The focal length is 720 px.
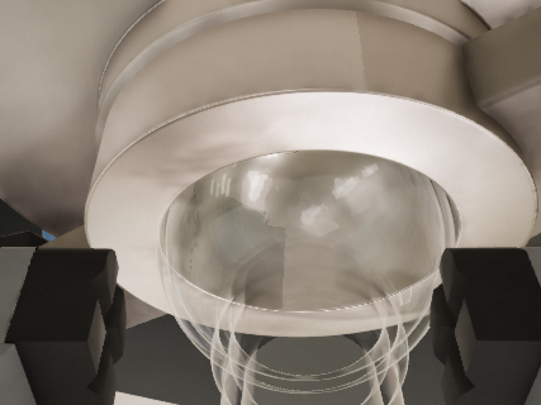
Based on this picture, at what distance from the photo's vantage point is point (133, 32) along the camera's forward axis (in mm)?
119

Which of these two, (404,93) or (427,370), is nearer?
(404,93)

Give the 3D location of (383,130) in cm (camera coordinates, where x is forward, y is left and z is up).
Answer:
(10.2, -1.6, 1.0)

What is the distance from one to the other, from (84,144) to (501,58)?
82 mm

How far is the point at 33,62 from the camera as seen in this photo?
0.415 feet

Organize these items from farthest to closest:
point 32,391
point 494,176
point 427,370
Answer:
point 427,370
point 494,176
point 32,391

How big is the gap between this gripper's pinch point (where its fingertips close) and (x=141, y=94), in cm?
3.5

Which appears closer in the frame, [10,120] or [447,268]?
[447,268]

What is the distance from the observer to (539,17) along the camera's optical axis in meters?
0.10

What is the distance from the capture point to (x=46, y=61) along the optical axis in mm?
126

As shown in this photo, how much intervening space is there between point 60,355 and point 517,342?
0.170ft

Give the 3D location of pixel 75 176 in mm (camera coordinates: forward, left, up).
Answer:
(153, 42, 6)

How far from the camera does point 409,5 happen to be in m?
0.11

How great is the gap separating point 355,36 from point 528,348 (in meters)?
0.05

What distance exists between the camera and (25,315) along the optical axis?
8.3 cm

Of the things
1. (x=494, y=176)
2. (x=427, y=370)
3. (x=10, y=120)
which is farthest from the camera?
(x=427, y=370)

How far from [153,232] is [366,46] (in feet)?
0.16

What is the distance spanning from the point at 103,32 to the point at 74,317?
0.06 metres

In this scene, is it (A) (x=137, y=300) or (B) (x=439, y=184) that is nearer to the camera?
(B) (x=439, y=184)

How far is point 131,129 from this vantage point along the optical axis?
106 millimetres

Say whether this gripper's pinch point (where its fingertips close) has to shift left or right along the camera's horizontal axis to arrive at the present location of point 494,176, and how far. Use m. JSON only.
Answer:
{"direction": "right", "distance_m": 0.033}

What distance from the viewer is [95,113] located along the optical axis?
137mm

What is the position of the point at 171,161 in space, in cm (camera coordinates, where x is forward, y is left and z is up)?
(10.7, 1.5, 0.6)

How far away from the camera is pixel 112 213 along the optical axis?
4.63 inches

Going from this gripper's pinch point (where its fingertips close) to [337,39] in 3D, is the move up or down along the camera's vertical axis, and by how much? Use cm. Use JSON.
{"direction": "up", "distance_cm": 3.3}

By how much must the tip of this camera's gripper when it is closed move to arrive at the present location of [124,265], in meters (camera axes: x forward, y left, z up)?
(0.031, 0.028, -0.002)
